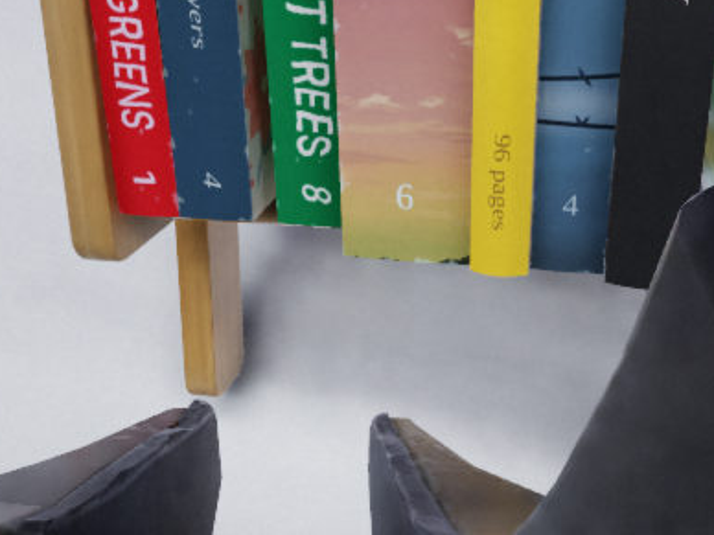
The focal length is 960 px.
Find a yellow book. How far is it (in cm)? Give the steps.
Position in the image: (503, 201)
Endpoints: (473, 111), (537, 112)
Size in pixels = √((537 − 473)² + (112 − 111)²) = 64 px
Physical size ≈ 1.2 cm
Depth = focal length × physical size ÷ size in pixels = 960 × 1.2 ÷ 64 = 18.0 cm
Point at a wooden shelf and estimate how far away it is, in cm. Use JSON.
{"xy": [100, 223], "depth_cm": 23.5}
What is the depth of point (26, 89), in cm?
41.0
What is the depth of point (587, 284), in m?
0.330
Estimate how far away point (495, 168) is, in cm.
19.0
